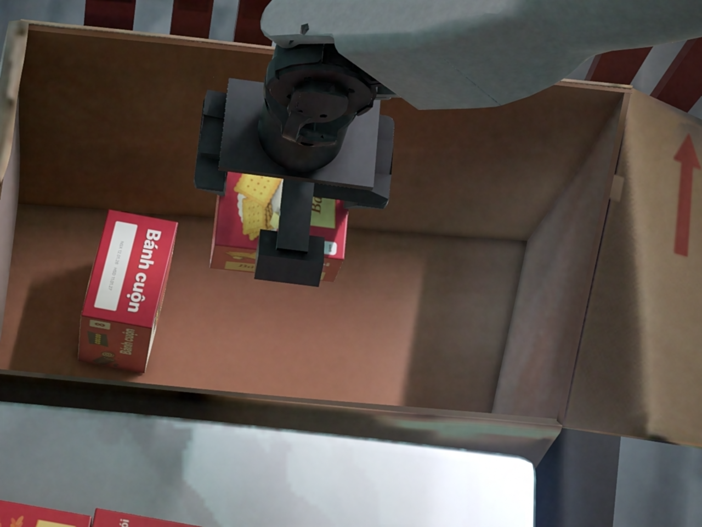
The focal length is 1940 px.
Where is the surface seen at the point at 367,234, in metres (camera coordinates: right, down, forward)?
(0.015, -0.026, 1.777)

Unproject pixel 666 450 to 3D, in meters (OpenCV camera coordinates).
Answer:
(0.367, 0.218, 2.261)

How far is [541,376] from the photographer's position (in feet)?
5.045

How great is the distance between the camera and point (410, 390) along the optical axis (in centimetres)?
172.2

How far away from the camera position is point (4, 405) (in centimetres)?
131.3

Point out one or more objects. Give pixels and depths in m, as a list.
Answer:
- red snack box (110, 342): 1.630 m

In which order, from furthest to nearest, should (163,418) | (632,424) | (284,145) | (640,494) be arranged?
1. (640,494)
2. (632,424)
3. (163,418)
4. (284,145)

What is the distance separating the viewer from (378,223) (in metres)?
1.764

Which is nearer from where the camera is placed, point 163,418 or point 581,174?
point 163,418

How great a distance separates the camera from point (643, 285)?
4.899ft

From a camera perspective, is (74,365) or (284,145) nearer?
(284,145)

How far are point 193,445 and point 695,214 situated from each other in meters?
0.468

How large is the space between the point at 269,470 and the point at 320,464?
36 mm

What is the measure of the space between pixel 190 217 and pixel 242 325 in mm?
114

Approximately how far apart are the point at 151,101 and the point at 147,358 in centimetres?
23.4

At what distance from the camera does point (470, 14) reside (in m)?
1.049

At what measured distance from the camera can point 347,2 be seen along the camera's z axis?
1105 millimetres

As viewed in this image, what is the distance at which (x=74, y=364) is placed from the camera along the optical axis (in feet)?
5.527
